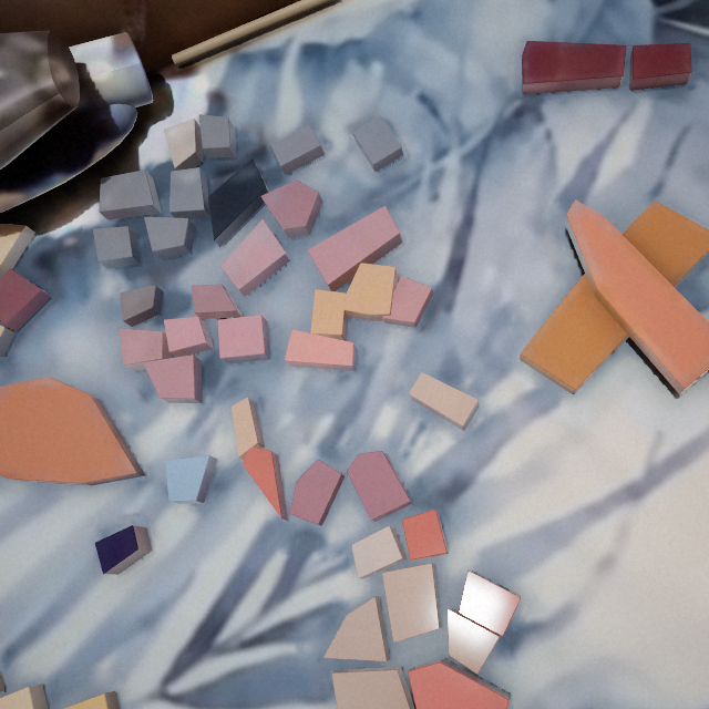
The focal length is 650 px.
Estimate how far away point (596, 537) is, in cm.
15.1
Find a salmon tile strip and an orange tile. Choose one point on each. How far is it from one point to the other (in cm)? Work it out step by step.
Salmon tile strip: pixel (671, 339), depth ≈ 15.2 cm
Orange tile: pixel (40, 448), depth ≈ 18.5 cm
Gap across the image ≈ 16.6 cm
Depth gap = 18.5 − 15.2 = 3.3 cm
Distance = √(gap across the image² + depth gap²) = √(16.6² + 3.3²) = 16.9 cm
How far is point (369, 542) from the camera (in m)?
0.15
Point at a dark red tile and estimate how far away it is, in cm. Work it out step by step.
Location: (561, 68)
Edge pixels: (522, 67), (624, 67)
Apparent span = 624 − 522 = 102 px
Physical span ≈ 2.8 cm
Depth = focal length × physical span / apparent span = 650 × 2.8 / 102 = 17.8 cm
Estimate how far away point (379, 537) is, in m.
0.15
